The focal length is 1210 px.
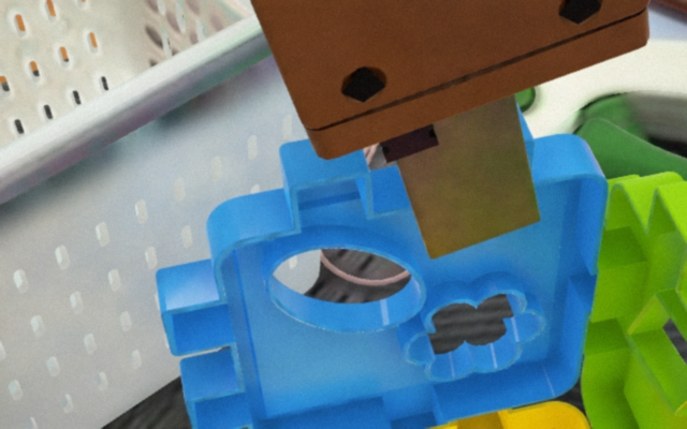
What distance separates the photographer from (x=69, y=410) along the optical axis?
349mm

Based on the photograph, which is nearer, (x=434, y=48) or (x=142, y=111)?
(x=434, y=48)

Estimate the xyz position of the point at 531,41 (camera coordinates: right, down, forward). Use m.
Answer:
(0.022, -0.020, 0.142)

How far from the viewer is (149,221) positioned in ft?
1.047

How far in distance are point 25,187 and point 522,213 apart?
112 mm

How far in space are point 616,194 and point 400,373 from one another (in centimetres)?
8.9

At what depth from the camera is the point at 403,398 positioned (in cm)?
35.2

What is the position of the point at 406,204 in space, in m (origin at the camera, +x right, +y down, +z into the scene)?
(0.014, -0.002, 0.273)

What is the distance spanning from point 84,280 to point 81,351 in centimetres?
2.8

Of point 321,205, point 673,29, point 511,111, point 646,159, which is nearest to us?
point 511,111

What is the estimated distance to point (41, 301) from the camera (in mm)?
310

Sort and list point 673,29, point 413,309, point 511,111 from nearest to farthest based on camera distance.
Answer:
1. point 511,111
2. point 413,309
3. point 673,29

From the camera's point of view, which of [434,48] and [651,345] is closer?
[434,48]

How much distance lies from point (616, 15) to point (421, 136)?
1.09 inches

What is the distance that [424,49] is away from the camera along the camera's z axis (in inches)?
5.48

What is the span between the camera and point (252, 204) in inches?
10.83

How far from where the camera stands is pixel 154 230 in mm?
322

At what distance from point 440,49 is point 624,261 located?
0.178m

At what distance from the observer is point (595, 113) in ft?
1.332

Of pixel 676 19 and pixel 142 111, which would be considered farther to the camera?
pixel 676 19

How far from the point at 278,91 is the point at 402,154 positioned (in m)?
0.172

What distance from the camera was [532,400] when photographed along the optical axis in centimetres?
34.4

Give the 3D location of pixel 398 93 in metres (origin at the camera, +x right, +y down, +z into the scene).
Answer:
(0.007, -0.014, 0.143)
